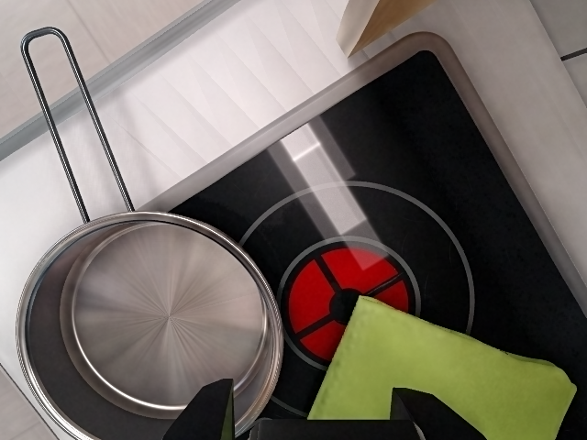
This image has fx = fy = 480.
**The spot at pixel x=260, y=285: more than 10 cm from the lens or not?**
yep

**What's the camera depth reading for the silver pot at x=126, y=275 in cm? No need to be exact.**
Close to 20 cm.

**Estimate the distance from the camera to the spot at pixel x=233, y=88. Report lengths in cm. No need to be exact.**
About 19 cm from the camera.

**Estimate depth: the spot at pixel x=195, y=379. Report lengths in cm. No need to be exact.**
I'd estimate 21 cm.

